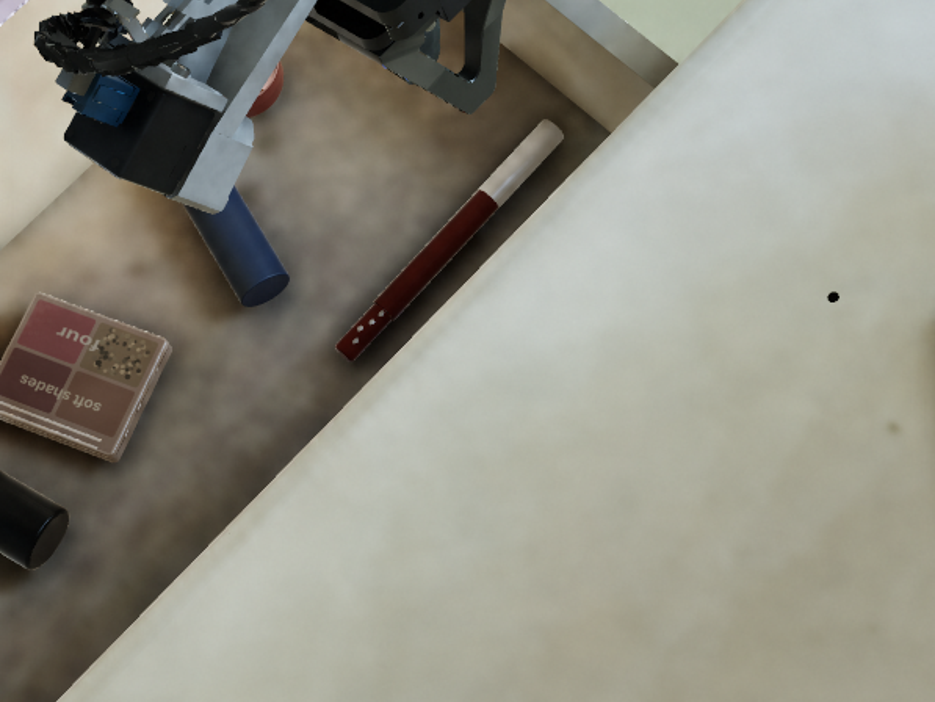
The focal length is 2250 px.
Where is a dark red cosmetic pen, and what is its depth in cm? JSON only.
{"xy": [356, 339], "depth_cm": 89.4}
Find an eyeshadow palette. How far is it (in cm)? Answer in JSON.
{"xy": [91, 364], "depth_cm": 89.2}
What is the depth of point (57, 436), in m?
0.88
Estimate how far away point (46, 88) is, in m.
0.88
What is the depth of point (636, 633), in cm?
72.6
